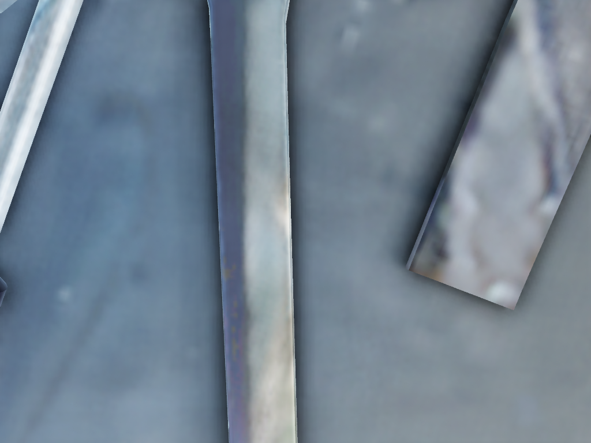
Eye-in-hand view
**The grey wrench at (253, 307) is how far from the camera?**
approximately 116 millimeters

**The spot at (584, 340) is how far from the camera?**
approximately 122 millimeters

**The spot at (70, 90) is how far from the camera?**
approximately 121 millimeters

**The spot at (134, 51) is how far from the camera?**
approximately 120 millimeters

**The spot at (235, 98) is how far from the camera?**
approximately 115 millimeters

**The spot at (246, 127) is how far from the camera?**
approximately 115 millimeters

